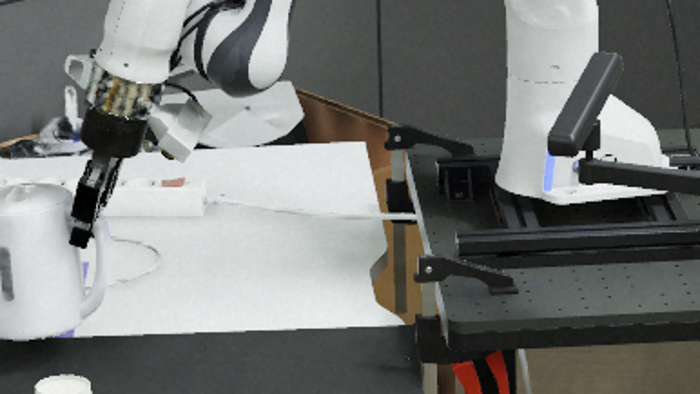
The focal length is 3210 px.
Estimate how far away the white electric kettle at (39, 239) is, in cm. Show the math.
True size ≈ 18.3 cm
Endpoints: (32, 183), (51, 335)
Size in pixels = √((51 - 32)² + (335 - 183)²) = 153 px
Depth = focal length × true size / size in pixels = 3210 × 18.3 / 153 = 383.9 cm
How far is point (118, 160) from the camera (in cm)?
379.5
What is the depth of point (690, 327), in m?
3.698
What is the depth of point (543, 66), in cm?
385.8
